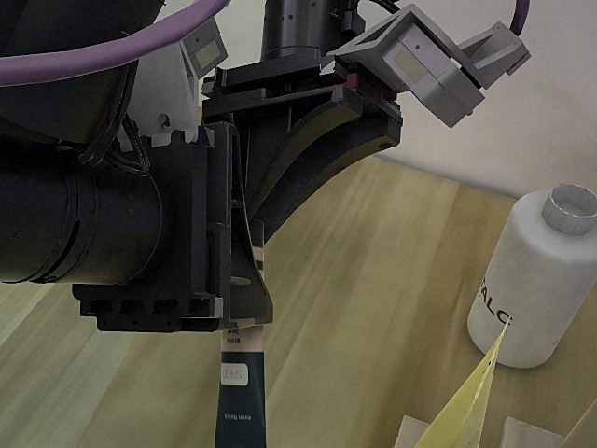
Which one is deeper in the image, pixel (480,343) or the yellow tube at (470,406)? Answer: pixel (480,343)
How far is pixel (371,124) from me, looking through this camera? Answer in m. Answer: around 0.358 metres
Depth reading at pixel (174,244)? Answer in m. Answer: around 0.274 metres
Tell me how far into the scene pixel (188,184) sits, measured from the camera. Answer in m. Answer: around 0.274 metres
